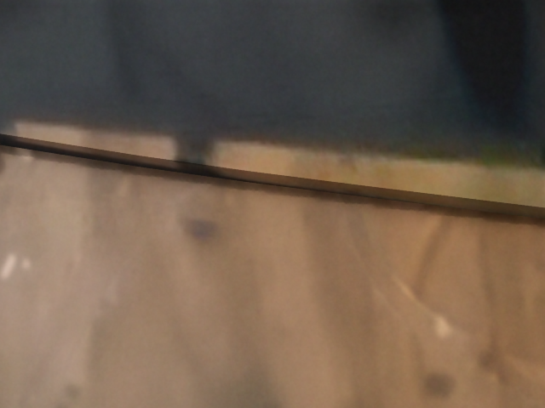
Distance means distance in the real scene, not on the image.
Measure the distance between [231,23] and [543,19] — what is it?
0.268ft

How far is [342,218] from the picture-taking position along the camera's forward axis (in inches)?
19.02

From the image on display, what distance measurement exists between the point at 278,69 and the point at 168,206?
0.045 meters

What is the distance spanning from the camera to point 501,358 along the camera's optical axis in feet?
1.548

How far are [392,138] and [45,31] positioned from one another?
0.092 meters

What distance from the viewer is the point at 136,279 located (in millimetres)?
473

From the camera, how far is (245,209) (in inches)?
18.98

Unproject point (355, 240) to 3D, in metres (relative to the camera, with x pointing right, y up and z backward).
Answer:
(0.021, -0.009, -0.481)

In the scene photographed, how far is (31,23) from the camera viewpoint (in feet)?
1.606

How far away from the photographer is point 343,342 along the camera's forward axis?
0.471 meters

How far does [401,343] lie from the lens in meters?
0.471

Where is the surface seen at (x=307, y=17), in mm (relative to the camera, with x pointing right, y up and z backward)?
(9, 48, -496)

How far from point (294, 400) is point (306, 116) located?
7.3 centimetres

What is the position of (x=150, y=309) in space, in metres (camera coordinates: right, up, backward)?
(-0.030, -0.026, -0.470)

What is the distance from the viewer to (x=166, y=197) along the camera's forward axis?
48.2 centimetres

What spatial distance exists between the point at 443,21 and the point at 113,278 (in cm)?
10.9

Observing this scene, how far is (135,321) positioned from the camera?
469mm

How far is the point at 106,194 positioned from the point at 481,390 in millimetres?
105
